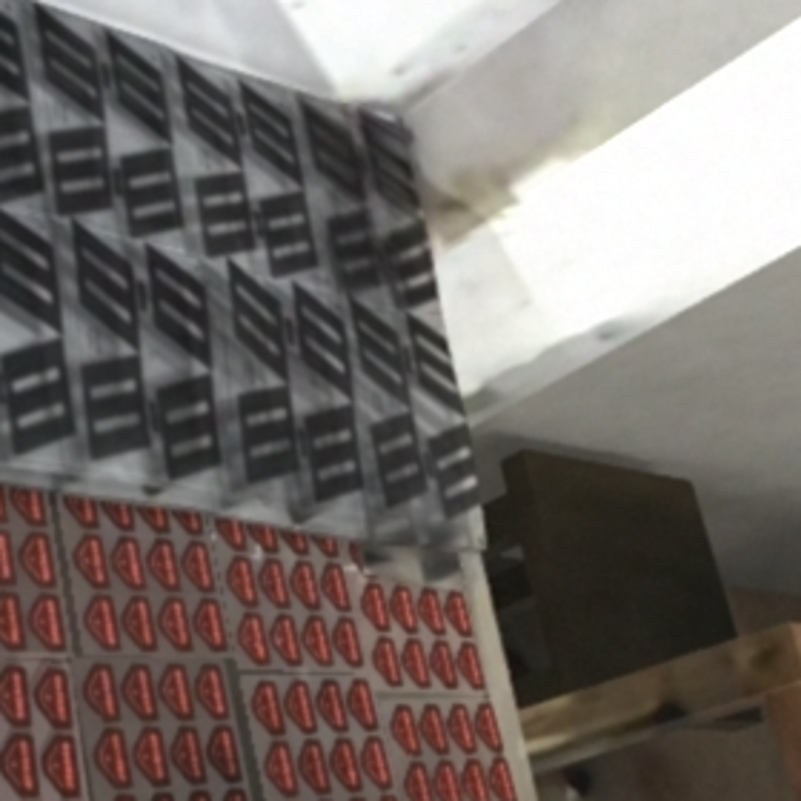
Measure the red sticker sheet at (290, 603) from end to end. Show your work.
Physical size: about 10.0 cm
Opposite edges: (276, 529), (303, 671)
Apparent size = sqrt((303 - 276)^2 + (671 - 529)^2) = 145 px
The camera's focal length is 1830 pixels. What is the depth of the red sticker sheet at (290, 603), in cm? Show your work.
Distance from the camera = focal length * physical size / apparent size = 1830 * 10.0 / 145 = 126.2 cm
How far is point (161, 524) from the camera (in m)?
1.199
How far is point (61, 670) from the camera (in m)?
1.087
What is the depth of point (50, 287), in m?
1.218
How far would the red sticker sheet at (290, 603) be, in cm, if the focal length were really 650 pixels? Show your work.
Distance from the camera = focal length * physical size / apparent size = 650 * 10.0 / 145 = 44.8 cm
